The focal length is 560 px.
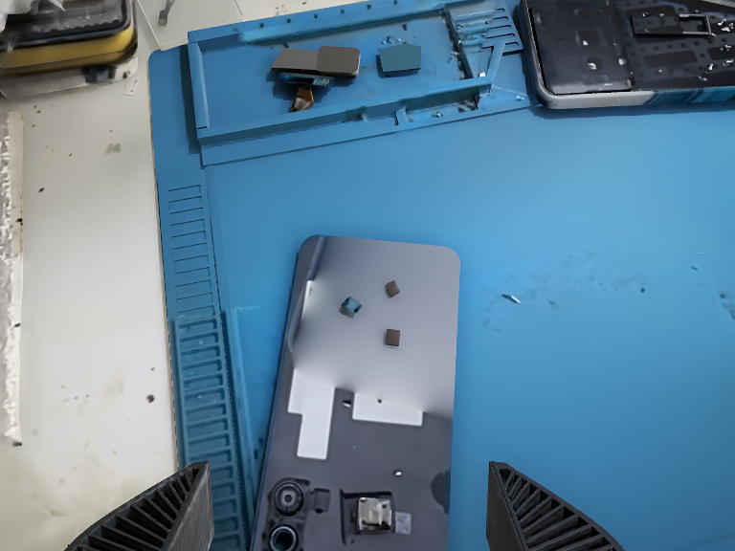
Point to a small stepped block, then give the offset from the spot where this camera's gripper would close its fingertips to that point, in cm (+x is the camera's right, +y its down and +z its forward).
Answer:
(310, 60), offset (-3.0, -17.5, 10.4)

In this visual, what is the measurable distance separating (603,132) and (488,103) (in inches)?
2.30

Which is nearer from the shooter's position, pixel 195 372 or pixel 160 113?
pixel 195 372

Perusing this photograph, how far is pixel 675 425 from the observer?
224 mm

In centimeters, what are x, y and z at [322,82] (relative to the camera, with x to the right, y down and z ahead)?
(-2.3, -9.7, 28.0)

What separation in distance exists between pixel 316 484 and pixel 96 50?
9.18 inches

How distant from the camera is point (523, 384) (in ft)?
0.76

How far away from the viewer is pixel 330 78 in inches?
11.12

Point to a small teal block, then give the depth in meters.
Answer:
(404, 62), 0.292 meters

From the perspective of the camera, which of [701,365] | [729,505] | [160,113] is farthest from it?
[160,113]

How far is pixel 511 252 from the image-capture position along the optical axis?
0.832 feet

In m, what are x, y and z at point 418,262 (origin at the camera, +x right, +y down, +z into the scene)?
(0.023, -0.006, 0.248)

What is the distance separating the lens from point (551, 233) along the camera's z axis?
257mm

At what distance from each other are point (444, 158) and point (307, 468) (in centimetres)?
15.7

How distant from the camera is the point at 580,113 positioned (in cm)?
28.2

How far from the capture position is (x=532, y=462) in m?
0.22

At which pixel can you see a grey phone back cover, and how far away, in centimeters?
(378, 421), 22.2 centimeters

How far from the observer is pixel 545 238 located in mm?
256

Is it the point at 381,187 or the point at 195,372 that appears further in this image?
the point at 381,187

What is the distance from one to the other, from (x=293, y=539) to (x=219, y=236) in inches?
5.24
